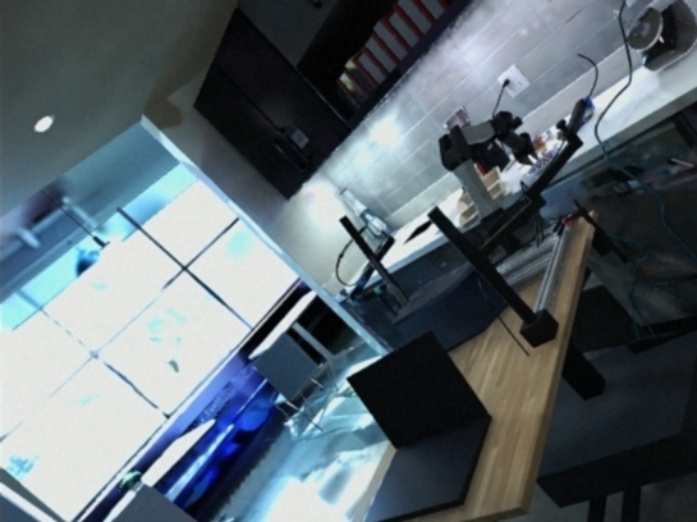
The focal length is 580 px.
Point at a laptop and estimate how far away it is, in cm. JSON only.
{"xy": [431, 426], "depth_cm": 147.0}
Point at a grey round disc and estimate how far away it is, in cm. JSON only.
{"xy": [637, 37], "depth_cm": 191.8}
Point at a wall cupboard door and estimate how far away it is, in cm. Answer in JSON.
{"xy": [237, 54], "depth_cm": 289.9}
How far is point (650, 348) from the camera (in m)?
1.954
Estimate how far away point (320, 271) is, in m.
3.609
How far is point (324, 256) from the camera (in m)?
3.648
